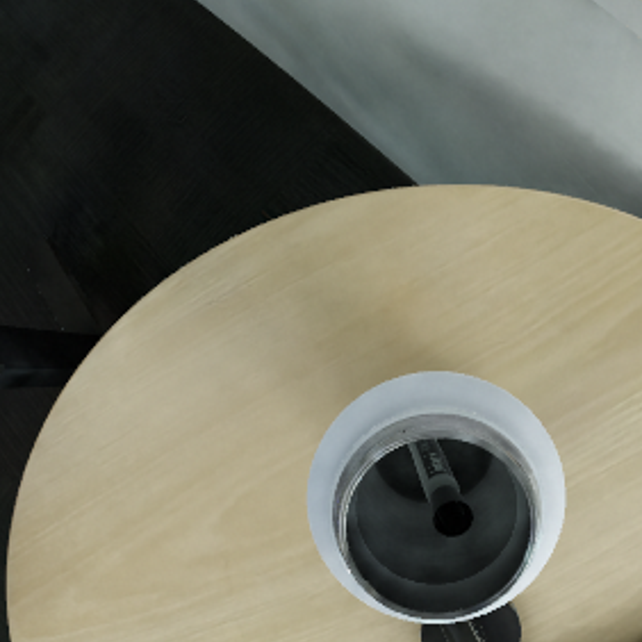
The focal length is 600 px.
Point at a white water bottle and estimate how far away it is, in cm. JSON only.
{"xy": [515, 472], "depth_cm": 16.2}
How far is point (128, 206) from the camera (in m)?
1.106
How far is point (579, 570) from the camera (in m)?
0.378
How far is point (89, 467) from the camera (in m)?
0.394
